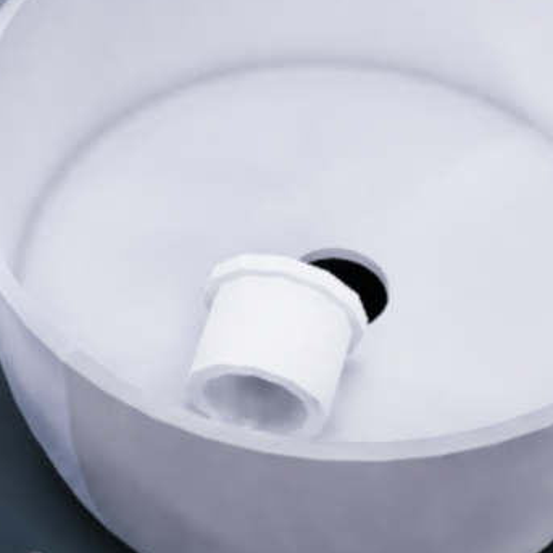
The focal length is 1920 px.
Q: Does the point at (502, 24) sit beyond the 0.5 m mark from the camera?
A: nope
Q: What's the length of the vector from the point at (178, 194) to the white cup seen at (453, 186)? Tell me briefly.
A: About 0.044 m apart.
Q: Work out how far the white cup seen at (453, 186) is from the camera's viewpoint. Answer in a sentence.
A: The depth is 0.309 m.
